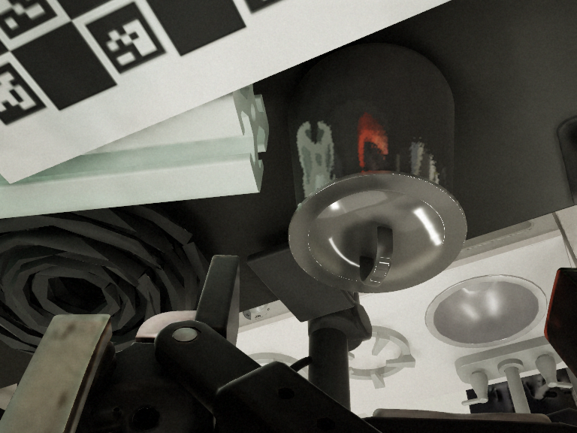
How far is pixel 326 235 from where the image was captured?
0.175 m

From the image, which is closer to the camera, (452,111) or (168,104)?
(168,104)

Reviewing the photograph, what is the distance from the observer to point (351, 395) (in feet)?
3.200

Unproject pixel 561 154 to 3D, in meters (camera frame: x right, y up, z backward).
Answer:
(0.113, 0.026, -0.237)

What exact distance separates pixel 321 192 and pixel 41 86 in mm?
83

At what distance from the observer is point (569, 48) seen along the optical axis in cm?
20.5

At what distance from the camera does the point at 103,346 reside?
0.104 meters

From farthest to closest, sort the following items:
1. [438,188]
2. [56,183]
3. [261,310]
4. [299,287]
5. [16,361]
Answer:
1. [261,310]
2. [16,361]
3. [299,287]
4. [56,183]
5. [438,188]

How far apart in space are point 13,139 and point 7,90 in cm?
1.7

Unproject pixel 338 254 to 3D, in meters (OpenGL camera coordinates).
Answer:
(0.016, -0.012, -0.180)

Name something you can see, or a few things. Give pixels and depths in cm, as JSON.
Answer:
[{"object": "small pot lid", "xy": [363, 221], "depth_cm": 16.9}]

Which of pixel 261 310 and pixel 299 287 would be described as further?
pixel 261 310

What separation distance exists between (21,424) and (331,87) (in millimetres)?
144

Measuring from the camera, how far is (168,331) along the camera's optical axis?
111 millimetres

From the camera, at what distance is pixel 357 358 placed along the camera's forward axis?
89.5 cm

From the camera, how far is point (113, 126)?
167mm

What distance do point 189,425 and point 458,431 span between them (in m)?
0.051

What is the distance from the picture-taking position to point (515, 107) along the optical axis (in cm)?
22.3
